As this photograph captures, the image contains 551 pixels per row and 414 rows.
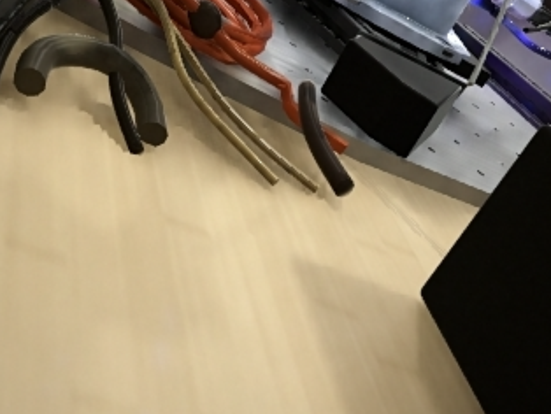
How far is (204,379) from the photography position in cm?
28.5

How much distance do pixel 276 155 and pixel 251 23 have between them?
13.4 cm

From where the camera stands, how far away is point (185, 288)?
1.055ft

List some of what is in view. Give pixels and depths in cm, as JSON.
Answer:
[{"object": "beige cord", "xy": [183, 42], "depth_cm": 46.7}]

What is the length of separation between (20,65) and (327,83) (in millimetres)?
226

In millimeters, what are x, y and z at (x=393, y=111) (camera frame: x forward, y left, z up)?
(530, -64, 52)

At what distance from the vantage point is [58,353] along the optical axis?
0.849ft

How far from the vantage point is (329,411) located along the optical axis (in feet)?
1.01

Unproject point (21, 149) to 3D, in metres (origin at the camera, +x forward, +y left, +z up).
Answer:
(0.340, 0.089, 0.020)

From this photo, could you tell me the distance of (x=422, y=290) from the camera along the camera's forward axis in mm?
411

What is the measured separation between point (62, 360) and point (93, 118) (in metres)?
0.16

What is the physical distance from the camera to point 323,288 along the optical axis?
1.238 feet

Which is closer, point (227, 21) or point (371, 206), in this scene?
point (371, 206)

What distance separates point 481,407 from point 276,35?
32.8 centimetres

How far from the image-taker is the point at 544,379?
13.05 inches

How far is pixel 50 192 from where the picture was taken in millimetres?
326
